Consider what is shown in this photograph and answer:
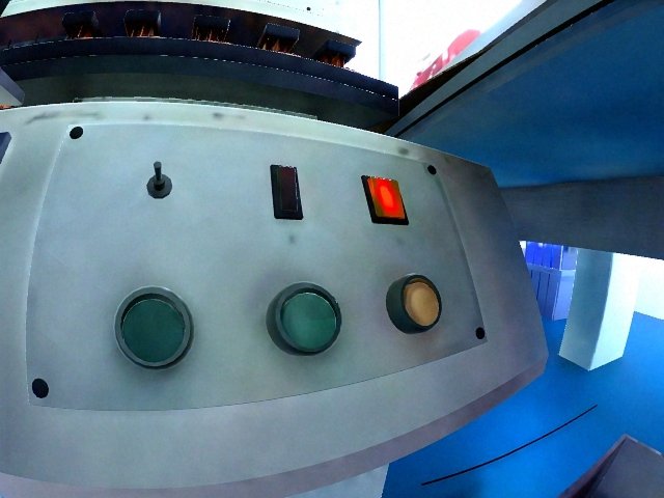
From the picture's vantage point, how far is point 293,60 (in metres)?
0.215

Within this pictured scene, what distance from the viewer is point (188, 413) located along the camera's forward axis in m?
0.090

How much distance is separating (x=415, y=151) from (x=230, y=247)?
0.150 metres

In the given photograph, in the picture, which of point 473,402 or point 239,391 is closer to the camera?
point 239,391

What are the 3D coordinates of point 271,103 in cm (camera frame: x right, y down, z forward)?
(-5.4, -12.9, 24.1)

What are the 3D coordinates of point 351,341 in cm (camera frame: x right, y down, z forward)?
(0.8, 4.1, 12.8)

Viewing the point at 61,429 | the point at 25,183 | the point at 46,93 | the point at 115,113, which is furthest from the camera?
the point at 46,93

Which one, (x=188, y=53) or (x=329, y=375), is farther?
(x=188, y=53)

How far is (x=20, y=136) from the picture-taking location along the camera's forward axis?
87 millimetres

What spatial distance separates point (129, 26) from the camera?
18.2 centimetres

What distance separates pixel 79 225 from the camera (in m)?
0.093

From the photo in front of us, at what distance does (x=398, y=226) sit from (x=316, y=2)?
0.483 metres

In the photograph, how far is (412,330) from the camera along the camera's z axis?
13.5 centimetres

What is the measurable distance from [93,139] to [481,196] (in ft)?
0.877

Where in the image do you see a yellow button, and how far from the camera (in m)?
(421, 299), 0.141 m

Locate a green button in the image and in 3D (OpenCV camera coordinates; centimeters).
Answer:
(155, 343), at (-5.9, 3.2, 8.5)

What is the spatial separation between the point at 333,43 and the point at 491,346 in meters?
0.310

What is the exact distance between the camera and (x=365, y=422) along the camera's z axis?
0.117 metres

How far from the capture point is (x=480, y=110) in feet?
0.688
